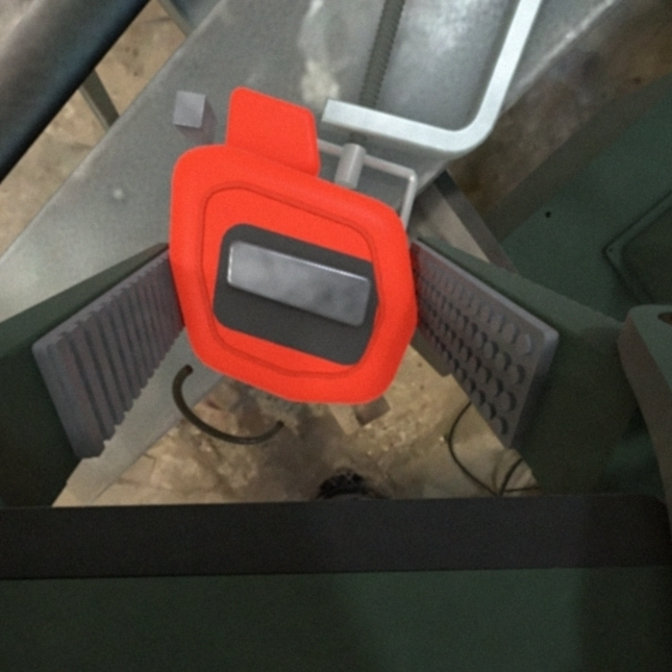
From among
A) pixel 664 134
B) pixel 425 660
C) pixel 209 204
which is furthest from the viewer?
pixel 664 134

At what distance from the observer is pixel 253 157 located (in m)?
0.090

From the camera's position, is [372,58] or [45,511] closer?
[45,511]

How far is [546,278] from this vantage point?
0.771m

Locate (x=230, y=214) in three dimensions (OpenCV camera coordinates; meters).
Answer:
(-0.028, -0.030, 0.089)

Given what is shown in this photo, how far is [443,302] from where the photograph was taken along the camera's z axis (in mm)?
88

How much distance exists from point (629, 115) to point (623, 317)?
1.280 feet

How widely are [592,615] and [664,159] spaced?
38.97 inches

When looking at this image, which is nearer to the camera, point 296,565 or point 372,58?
point 296,565

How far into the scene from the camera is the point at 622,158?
748 millimetres

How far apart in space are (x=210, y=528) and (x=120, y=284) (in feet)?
0.214

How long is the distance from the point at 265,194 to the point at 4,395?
68 millimetres

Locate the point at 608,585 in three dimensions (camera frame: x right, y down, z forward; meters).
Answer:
(0.015, 0.014, 0.021)

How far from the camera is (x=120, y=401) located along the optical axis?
64 mm

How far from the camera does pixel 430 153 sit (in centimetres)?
14.4

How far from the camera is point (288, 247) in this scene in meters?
0.092

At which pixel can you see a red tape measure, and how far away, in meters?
[339,309], 0.094 meters

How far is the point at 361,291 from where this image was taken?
94 mm
